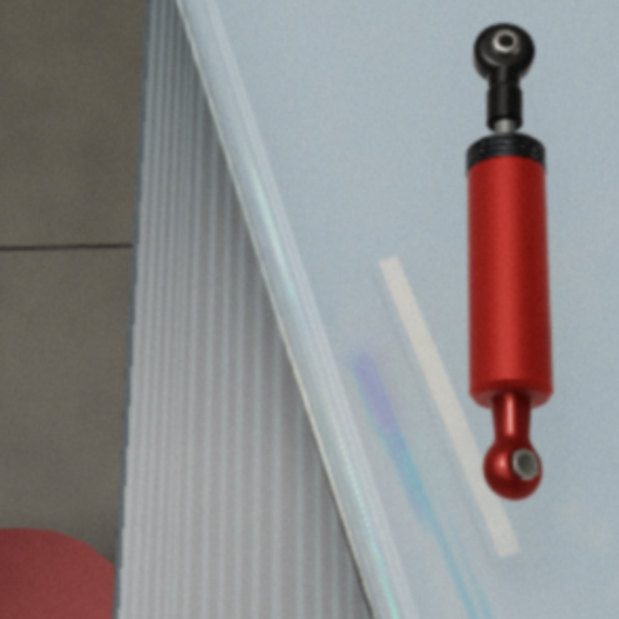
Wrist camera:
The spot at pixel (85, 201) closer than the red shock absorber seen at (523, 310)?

no

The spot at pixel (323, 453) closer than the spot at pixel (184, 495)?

yes

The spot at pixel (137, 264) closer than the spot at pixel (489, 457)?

no

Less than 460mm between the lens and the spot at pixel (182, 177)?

yes

